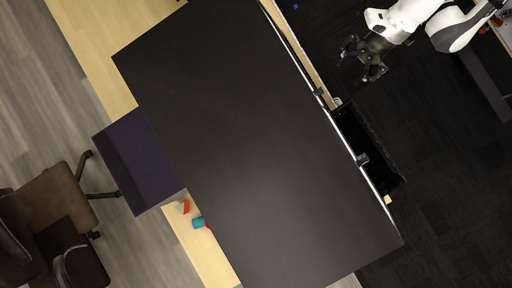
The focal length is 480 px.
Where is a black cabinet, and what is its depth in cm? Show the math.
Pixel: (231, 137)
Endpoints: (181, 6), (339, 279)
Apparent size = sqrt((339 - 181)^2 + (279 - 6)^2) = 315 px
Real size ≈ 76.3 cm
Distance = focal length * real size / apparent size = 480 * 76.3 / 315 = 116.3 cm
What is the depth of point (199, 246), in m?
2.001
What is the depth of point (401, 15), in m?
1.188
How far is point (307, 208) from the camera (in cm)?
113.1
